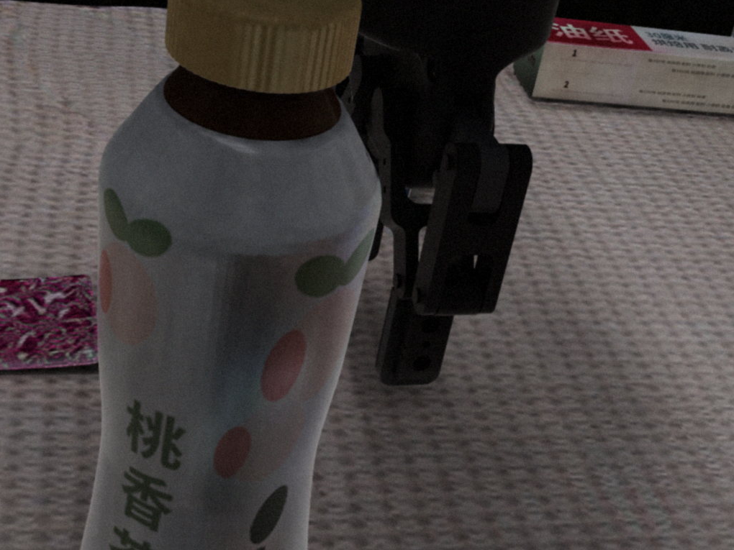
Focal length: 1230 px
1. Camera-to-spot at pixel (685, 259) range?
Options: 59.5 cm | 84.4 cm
59.5 cm
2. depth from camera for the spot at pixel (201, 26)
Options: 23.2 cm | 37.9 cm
23.2 cm
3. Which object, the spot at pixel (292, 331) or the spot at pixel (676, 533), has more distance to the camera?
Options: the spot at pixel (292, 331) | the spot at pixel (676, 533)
the spot at pixel (676, 533)
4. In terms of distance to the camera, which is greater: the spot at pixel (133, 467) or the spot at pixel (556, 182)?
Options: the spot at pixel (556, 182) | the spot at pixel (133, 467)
the spot at pixel (556, 182)
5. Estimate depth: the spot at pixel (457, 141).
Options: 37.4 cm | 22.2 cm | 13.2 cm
37.4 cm
